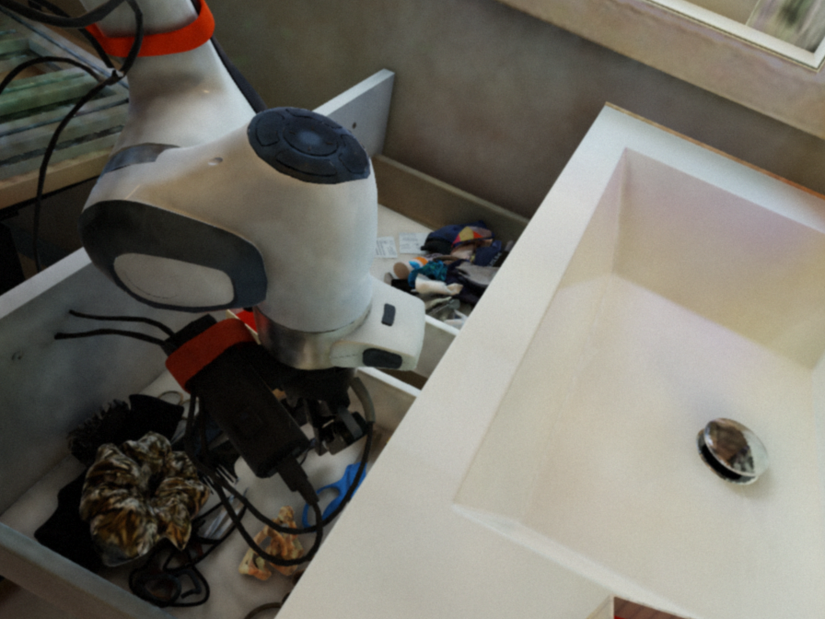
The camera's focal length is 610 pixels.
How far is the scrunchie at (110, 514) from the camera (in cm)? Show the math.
True size ≈ 9.1 cm
Opposite edges: (127, 441), (156, 543)
Size in pixels = √((156 − 127)² + (543 − 441)²) = 106 px
Depth = focal length × true size / size in pixels = 610 × 9.1 / 106 = 52.4 cm
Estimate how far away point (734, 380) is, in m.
0.69
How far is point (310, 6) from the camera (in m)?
0.88
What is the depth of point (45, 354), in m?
0.49
